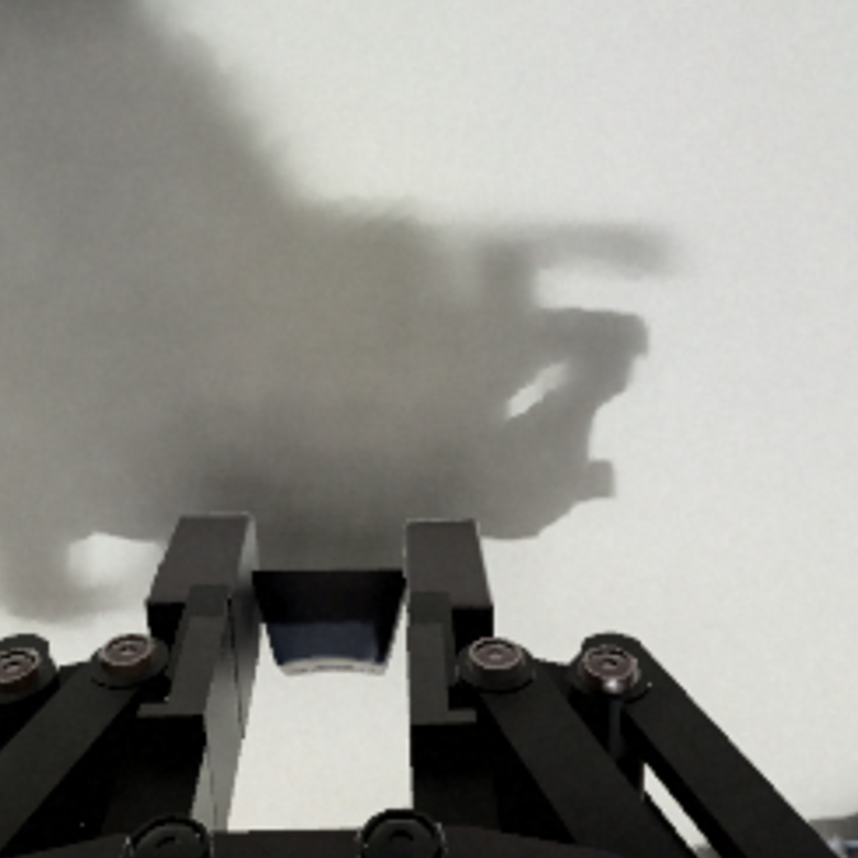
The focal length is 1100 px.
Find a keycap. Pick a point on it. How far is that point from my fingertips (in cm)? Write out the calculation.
Where the fingertips would meet: pixel (332, 564), depth ≈ 13.0 cm
Keycap: pixel (309, 639), depth ≈ 12.1 cm
Ahead = object depth - fingertip depth = 12.1 - 13.0 = -0.9 cm
Right of the fingertips ≈ -0.2 cm
Down from the fingertips ≈ 0.6 cm
Total distance = sqrt(ahead^2 + right^2 + down^2) = sqrt((-0.9)^2 + (-0.2)^2 + 0.6^2) = 1.1 cm
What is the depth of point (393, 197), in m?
0.104
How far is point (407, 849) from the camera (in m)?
0.072
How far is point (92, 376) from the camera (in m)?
0.118
